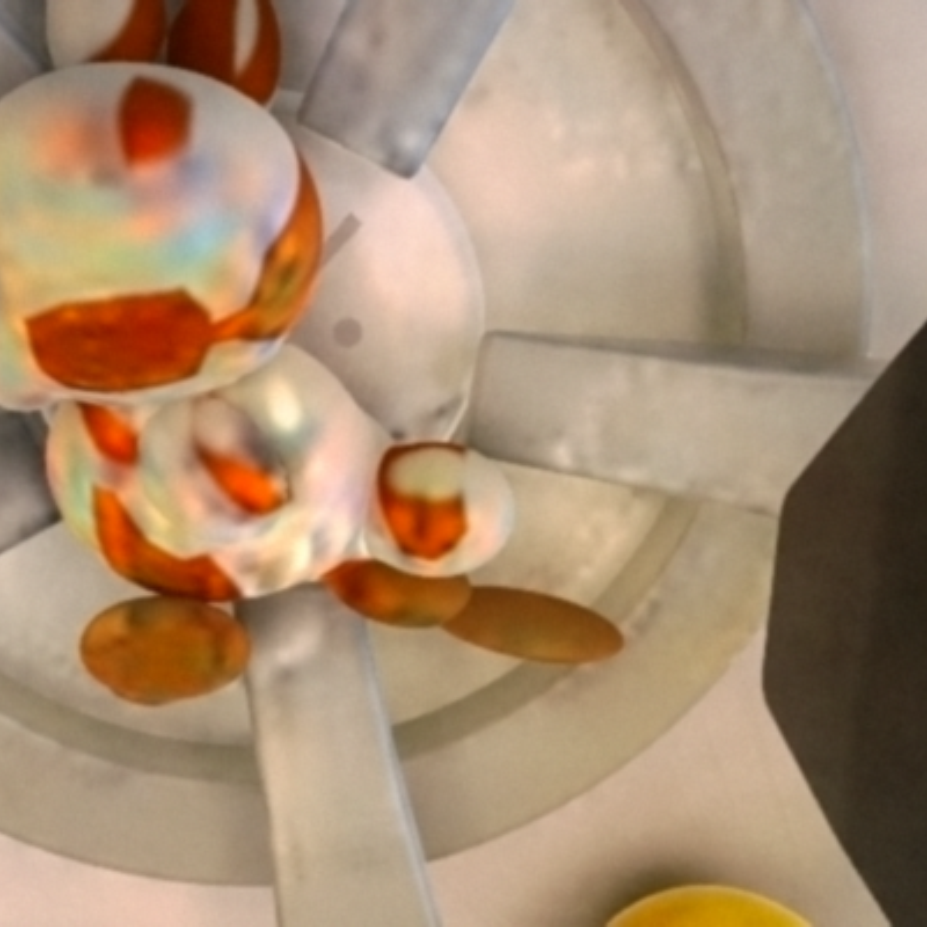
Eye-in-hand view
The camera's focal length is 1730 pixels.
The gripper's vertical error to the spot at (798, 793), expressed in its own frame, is 7 cm down.
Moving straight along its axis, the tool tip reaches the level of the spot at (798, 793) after 10 cm.
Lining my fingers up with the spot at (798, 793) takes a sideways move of 7 cm to the right.
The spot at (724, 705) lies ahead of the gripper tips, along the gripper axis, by 10 cm.
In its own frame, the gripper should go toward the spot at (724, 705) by 6 cm to the right and 6 cm down.
